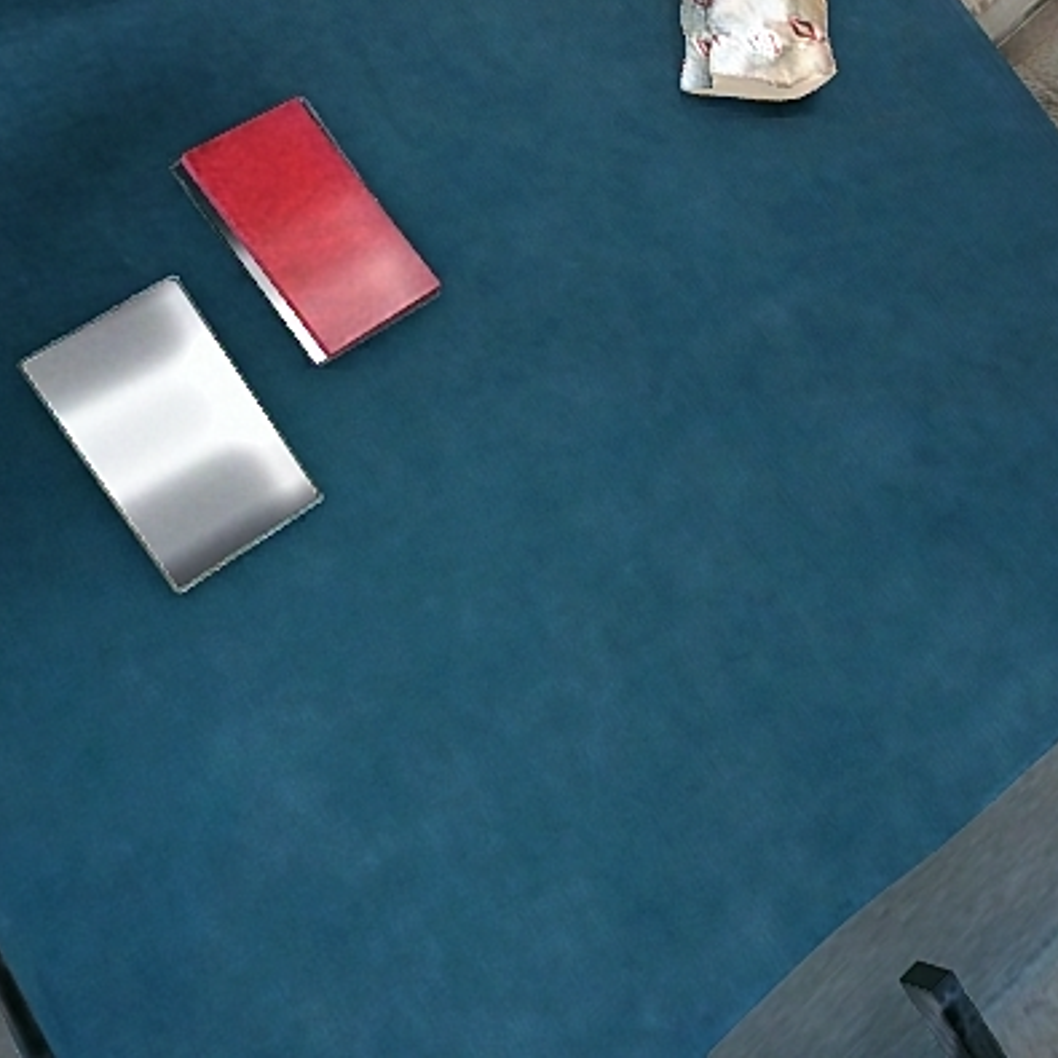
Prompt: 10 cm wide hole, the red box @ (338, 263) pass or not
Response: Yes

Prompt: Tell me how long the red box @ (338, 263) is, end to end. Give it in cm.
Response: Approximately 12.3 cm

